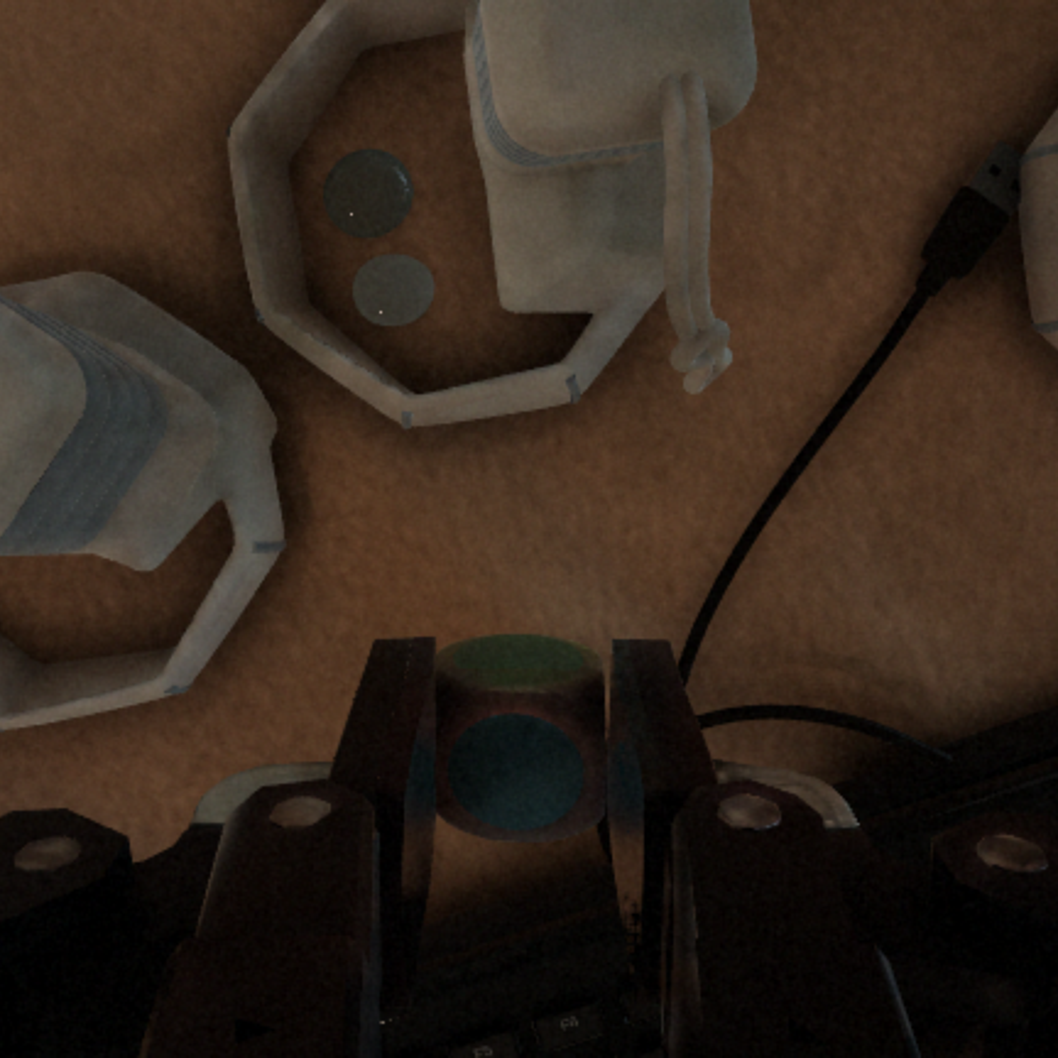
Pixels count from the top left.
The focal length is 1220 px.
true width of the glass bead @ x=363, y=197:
2.0 cm
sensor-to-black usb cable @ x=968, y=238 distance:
27.1 cm
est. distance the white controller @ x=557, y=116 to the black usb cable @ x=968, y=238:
15.1 cm
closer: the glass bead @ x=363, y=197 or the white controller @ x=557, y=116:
The white controller
